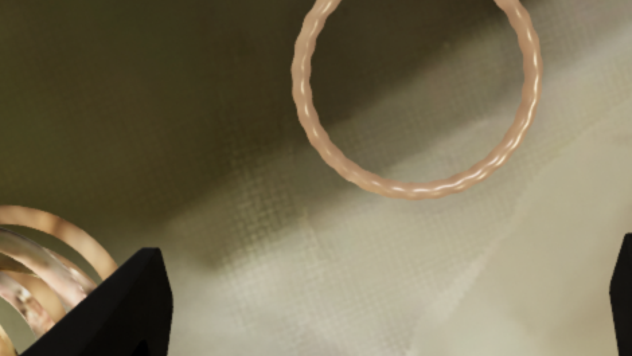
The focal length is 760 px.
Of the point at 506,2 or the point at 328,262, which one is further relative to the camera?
the point at 328,262

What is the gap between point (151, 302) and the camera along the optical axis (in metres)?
0.120

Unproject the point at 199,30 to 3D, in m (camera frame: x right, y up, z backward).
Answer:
(-0.026, 0.034, -0.176)

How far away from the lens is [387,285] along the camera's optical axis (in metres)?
0.187

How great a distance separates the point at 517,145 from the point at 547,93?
1.5 centimetres

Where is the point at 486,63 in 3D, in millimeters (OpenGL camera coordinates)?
(39, 26, -171)

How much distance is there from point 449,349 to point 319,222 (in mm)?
47

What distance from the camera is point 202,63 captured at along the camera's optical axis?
7.00 inches

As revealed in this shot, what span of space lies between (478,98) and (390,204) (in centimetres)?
3.3

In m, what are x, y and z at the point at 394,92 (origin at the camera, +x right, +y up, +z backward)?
(0.018, 0.020, -0.175)

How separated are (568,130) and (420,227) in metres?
0.042

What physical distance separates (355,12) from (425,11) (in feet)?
0.052

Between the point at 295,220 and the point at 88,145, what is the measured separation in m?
0.053

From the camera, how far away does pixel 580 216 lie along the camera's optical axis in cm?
17.8

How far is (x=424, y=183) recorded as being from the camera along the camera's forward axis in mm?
174

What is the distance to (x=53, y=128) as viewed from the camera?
0.608 ft

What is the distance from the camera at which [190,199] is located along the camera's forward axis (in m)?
0.187

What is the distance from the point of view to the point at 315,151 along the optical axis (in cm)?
18.0

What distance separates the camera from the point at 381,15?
17.1 cm

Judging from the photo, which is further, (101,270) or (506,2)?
(101,270)
